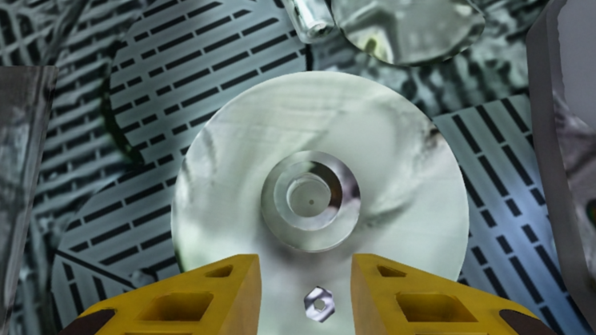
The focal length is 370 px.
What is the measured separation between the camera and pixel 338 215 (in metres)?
0.14

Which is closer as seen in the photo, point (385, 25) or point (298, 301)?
point (298, 301)

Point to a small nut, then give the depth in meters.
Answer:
(310, 303), 0.152 meters

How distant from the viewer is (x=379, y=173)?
16.6 centimetres

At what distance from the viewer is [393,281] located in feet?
0.24

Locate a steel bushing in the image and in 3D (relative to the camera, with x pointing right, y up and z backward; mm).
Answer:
(304, 16), at (4, 92, -226)

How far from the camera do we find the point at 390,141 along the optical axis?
0.560 ft

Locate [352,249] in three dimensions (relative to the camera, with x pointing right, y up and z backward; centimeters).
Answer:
(2.3, -3.5, -15.9)

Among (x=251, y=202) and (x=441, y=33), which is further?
(x=441, y=33)

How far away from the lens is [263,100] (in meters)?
0.18

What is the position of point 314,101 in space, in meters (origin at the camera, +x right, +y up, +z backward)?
(0.008, 0.031, -0.179)

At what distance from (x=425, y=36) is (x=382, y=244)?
13.3cm

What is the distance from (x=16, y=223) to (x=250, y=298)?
0.23 meters

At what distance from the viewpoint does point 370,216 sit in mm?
162

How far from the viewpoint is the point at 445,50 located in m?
0.22

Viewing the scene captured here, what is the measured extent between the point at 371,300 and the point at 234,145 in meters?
0.12

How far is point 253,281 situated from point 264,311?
83 millimetres

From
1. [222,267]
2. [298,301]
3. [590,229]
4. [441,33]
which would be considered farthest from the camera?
[441,33]

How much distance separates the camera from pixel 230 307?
65mm
